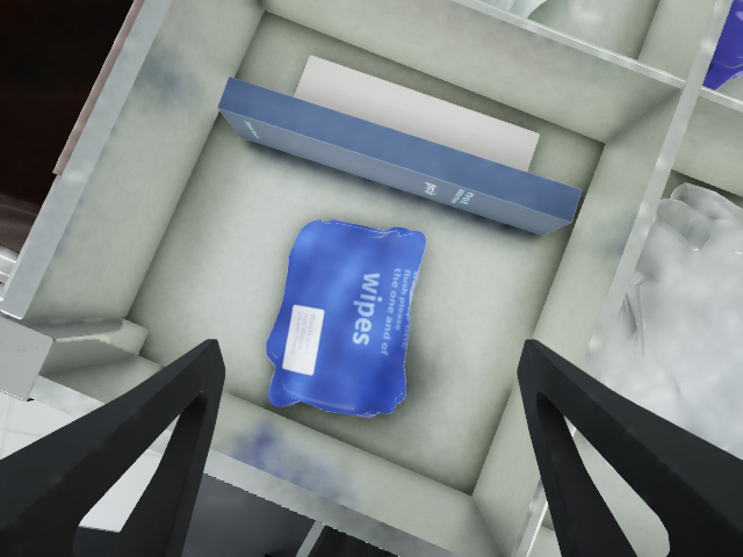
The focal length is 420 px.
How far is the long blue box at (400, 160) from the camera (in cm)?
20.7
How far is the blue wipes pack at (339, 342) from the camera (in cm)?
21.9
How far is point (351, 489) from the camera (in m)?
0.177
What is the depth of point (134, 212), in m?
0.206
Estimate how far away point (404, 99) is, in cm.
22.8
